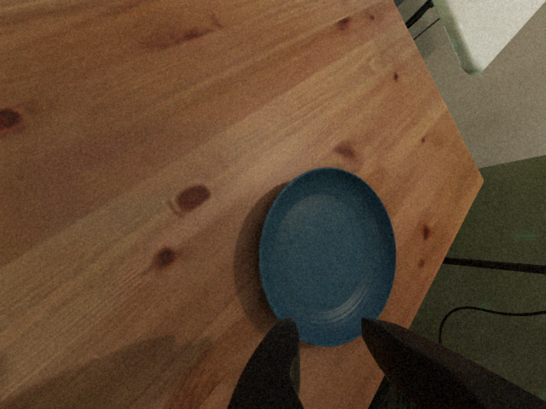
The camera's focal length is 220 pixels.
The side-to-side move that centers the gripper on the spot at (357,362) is 73 millimeters to the right.
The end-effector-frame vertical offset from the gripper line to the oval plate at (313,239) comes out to 48 millimeters up.
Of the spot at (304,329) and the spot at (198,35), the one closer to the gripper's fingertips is the spot at (304,329).
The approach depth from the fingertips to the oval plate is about 125 millimeters.
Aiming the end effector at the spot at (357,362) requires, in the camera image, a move down.
